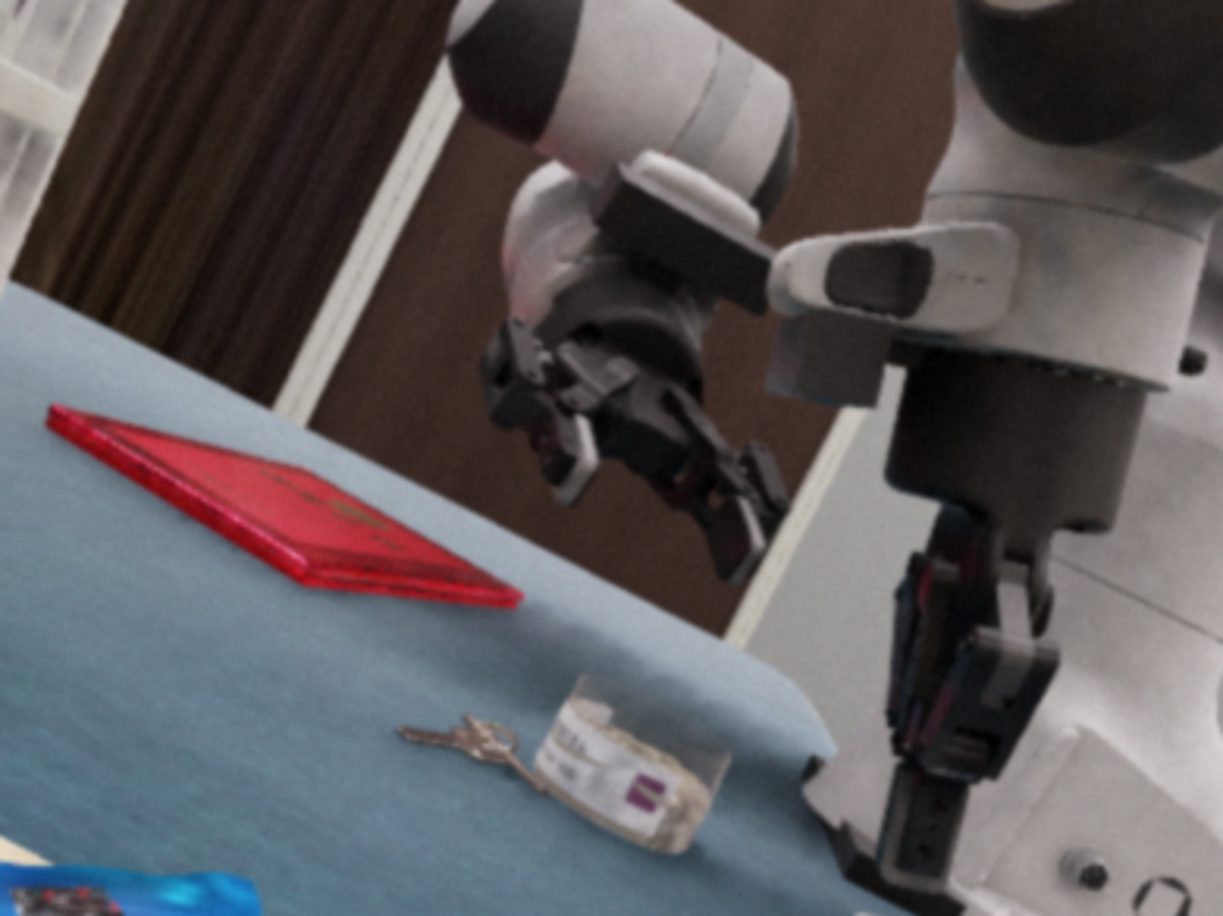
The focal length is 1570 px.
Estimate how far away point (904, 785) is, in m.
0.51
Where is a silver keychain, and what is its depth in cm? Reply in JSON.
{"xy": [484, 751], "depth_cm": 51.3}
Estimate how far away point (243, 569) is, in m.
0.62
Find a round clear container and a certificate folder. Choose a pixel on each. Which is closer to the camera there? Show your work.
Round clear container: at (653, 741), depth ~ 50.3 cm
Certificate folder: at (258, 516), depth ~ 67.1 cm
Depths: 50.3 < 67.1
Answer: round clear container
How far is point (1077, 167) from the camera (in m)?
0.47
